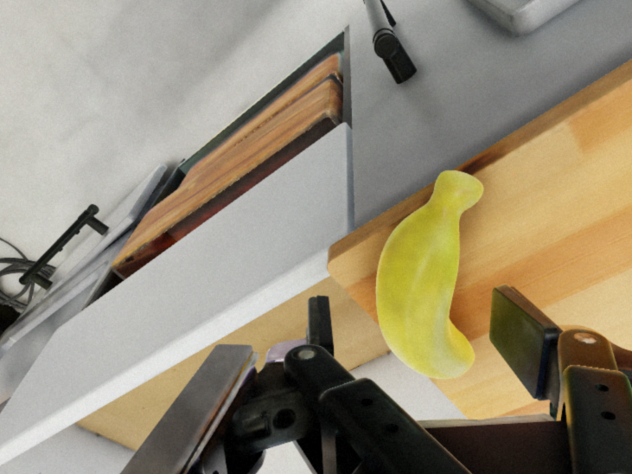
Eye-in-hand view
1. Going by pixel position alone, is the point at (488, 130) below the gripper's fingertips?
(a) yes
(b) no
(b)
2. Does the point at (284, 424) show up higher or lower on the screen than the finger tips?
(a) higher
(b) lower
(b)
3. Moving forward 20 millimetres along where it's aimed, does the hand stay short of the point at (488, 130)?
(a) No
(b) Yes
(b)
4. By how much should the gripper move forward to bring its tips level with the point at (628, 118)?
8 millimetres.
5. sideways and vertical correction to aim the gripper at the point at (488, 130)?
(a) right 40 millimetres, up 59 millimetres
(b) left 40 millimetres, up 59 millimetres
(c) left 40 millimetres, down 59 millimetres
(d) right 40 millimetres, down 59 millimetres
(a)
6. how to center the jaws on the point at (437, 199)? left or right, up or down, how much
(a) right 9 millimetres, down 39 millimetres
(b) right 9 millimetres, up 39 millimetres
(b)
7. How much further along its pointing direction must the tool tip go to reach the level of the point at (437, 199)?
5 millimetres.
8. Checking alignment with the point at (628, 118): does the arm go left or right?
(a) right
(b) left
(a)
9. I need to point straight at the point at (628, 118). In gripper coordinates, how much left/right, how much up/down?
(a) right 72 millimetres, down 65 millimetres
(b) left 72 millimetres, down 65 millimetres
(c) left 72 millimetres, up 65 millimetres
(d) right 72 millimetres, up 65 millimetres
(d)
